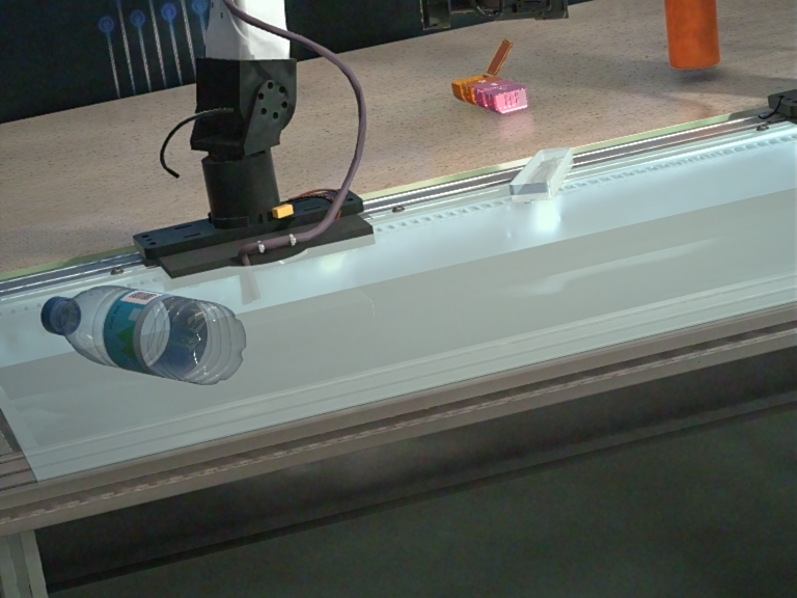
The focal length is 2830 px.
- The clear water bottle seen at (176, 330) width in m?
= 0.06
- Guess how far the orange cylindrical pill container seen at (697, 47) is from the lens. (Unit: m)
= 2.82
